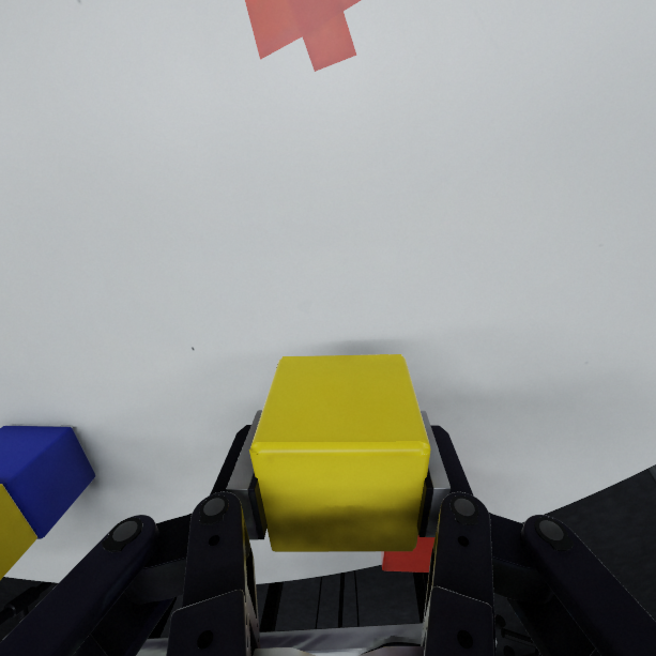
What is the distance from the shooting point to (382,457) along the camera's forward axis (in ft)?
0.279

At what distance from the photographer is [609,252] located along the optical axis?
162 millimetres

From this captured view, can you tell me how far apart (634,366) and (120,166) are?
0.301m

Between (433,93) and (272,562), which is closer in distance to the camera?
(433,93)

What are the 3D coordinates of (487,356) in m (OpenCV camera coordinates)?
(0.098, 0.018, 0.191)

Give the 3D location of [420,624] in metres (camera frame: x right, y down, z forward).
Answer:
(0.119, 0.377, 0.381)

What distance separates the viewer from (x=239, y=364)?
207 mm

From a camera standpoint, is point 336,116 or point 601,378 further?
point 601,378

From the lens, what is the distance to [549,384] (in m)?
0.194

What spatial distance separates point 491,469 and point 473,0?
0.842ft

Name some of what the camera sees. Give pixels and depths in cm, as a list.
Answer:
- blue cube (40, 474): 21.1 cm

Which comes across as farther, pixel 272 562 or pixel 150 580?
pixel 272 562

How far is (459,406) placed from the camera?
0.206 metres

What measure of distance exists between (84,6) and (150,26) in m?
0.025

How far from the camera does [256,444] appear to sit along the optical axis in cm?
8.8

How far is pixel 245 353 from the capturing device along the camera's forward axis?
0.668ft

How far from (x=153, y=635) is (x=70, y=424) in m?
0.548

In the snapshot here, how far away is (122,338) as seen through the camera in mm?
206
